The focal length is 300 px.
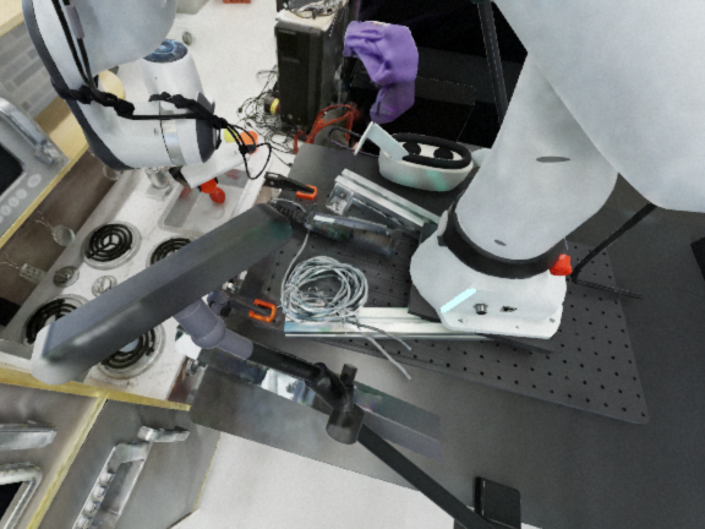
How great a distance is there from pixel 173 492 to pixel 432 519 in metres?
0.770

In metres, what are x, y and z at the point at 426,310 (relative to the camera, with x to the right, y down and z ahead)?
(0.103, 0.067, 0.467)

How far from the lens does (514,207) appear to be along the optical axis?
0.304m

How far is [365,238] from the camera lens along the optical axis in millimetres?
518

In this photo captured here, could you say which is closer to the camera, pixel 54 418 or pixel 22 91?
pixel 54 418

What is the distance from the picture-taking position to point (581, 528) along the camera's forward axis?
0.423 m

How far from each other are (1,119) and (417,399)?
708 mm

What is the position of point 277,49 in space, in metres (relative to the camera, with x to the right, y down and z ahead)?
(-0.354, -0.974, 1.342)

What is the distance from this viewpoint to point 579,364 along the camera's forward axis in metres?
0.517

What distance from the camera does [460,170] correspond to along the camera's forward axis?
616 millimetres

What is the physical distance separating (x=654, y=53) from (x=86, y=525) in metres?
0.712

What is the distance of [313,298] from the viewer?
463 millimetres

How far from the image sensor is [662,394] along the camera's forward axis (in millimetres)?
525

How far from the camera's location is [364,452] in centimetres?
42.1

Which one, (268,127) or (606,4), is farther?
(268,127)

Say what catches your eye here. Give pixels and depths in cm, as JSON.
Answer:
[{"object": "grey cable", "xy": [320, 267], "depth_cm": 49.3}, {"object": "black corded cylinder", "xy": [364, 235], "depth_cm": 51.8}, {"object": "headset", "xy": [432, 159], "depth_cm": 60.2}]

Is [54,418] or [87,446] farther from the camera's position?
[87,446]

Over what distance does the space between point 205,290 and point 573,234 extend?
0.708 meters
